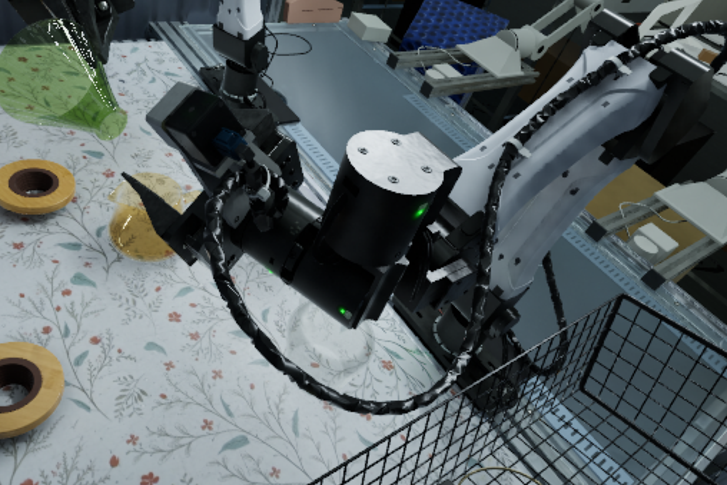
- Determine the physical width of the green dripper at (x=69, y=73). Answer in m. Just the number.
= 0.09
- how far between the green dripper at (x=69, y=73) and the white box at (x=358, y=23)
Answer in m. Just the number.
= 1.10
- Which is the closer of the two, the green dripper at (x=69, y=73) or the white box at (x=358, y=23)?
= green dripper
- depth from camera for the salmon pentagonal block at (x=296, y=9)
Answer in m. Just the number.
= 1.32
